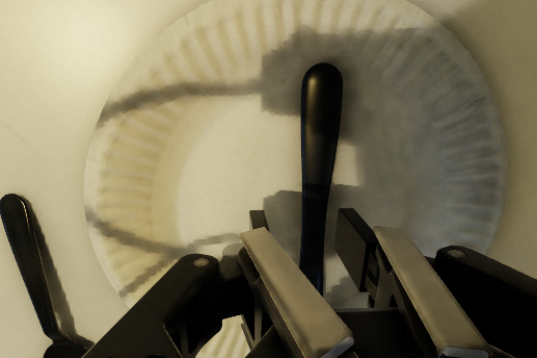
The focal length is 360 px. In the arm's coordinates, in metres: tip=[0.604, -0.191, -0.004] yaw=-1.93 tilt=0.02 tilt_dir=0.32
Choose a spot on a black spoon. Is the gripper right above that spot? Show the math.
Black spoon: pixel (22, 232)
Spot straight below the gripper: (286, 198)
Offset right in the picture ≈ -0.151 m
Offset up in the picture ≈ -0.015 m
Picture right, in the arm's axes = (cos(yaw), sin(yaw)) = (cos(-1.93), sin(-1.93)) = (-0.352, -0.936)
Picture up, in the arm's axes = (-sin(yaw), cos(yaw)) = (0.936, -0.352)
Move = offset right × picture right + offset up × picture up = -0.151 × (-0.352, -0.936) + (-0.015) × (0.936, -0.352) = (0.039, 0.147) m
Target = tip + move = (0.604, -0.191) + (0.039, 0.147) = (0.643, -0.044) m
Length of the move = √(0.039² + 0.147²) = 0.152 m
Lined up (within 0.02 m)? 0.152 ≥ 0.02, so no
